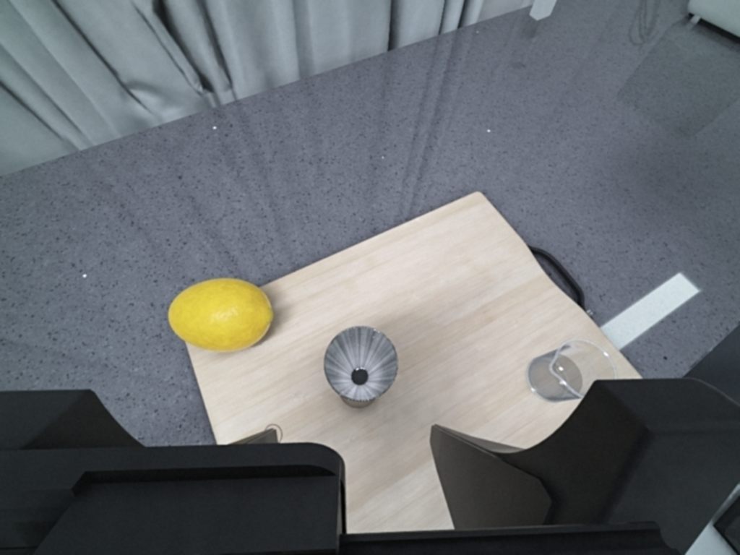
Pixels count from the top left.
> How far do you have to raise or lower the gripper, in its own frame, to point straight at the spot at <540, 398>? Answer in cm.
Move the gripper 9.7 centimeters down.
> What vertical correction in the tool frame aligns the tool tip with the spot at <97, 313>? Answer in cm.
It's 4.3 centimeters down in the gripper's frame.
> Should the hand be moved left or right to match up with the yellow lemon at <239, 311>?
Left, no doubt.
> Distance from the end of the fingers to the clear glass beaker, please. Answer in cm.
About 23.9 centimeters from the clear glass beaker.
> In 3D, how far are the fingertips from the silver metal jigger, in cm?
Around 9.5 centimeters, I'd say.
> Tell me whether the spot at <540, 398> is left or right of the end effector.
I'd say right.
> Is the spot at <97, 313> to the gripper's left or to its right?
Should be left.
